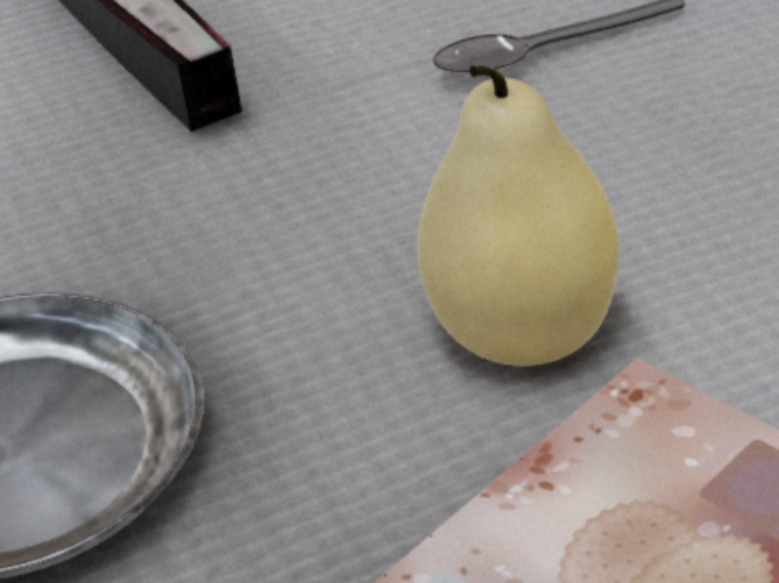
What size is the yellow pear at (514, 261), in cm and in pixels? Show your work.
True size ≈ 8.5 cm
Opposite edges: (482, 357), (559, 128)
Size in pixels = √((559 - 482)² + (357 - 128)²) = 242 px
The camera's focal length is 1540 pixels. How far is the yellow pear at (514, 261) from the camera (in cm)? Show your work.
Distance = focal length · true size / size in pixels = 1540 · 8.5 / 242 = 54.1 cm
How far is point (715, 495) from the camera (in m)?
0.457
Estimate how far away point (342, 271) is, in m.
0.615
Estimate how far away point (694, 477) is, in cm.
46.2
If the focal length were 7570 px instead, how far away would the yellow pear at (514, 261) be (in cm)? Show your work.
Distance = focal length · true size / size in pixels = 7570 · 8.5 / 242 = 265.9 cm
